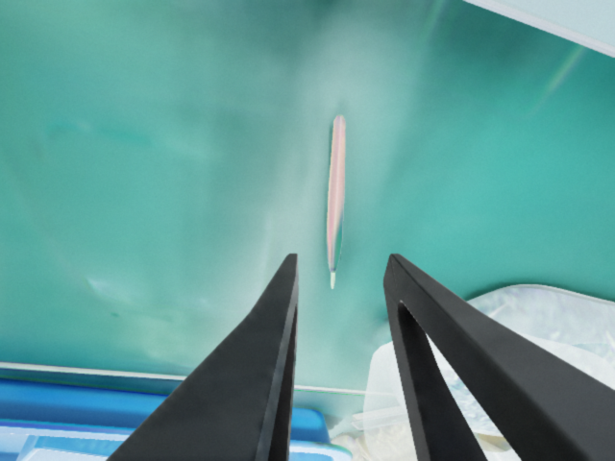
What is the fingertip distance to the surface at column 310, row 419? Round it. Tell me briefly.
roughly 8 inches
Am I closer to the surface at column 13, row 383 or to the thin tapered stick? Answer in a sentence.
The closer one is the thin tapered stick.
Determine whether the gripper is lined up with the surface at column 334, row 187 to a tolerance of 1.2 inches.
yes
